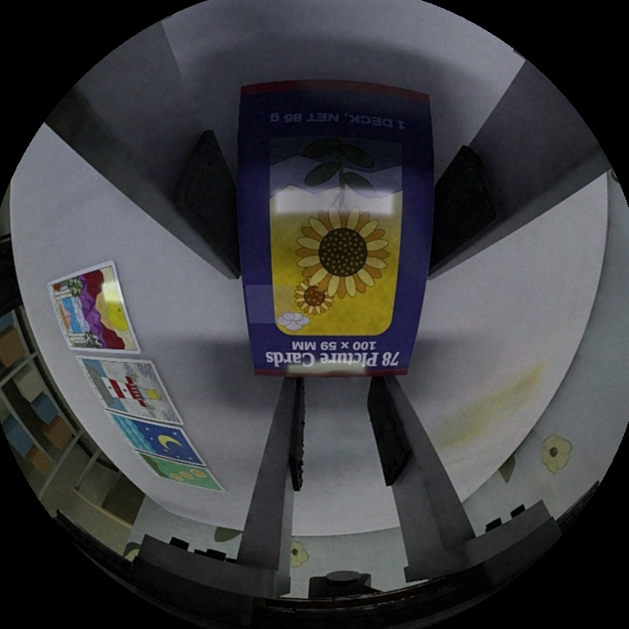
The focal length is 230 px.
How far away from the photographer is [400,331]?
0.245ft

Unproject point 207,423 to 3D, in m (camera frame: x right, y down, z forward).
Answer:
(-0.075, 0.077, 0.136)

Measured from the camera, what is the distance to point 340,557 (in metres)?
0.24

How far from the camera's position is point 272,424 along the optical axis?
0.200 feet

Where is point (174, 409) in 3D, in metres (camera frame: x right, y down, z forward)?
(-0.097, 0.065, 0.129)

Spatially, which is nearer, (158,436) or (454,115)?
(454,115)

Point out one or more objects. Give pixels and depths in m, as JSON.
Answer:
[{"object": "tarot card box", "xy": [361, 309], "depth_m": 0.072}, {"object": "colourful tarot card", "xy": [96, 291], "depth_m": 0.093}]

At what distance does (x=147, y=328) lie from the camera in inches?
4.15

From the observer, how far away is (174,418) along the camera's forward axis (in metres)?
0.13

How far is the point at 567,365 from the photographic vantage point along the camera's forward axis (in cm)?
13.5

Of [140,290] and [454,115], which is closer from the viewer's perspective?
[454,115]

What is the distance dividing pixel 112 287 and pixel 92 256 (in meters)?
0.03

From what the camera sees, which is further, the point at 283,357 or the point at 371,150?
the point at 283,357

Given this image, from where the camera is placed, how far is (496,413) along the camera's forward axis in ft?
0.48

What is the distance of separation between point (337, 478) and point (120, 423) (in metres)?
0.21

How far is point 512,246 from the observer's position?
90mm

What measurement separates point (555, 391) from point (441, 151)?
28.9cm

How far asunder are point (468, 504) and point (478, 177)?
0.52 m
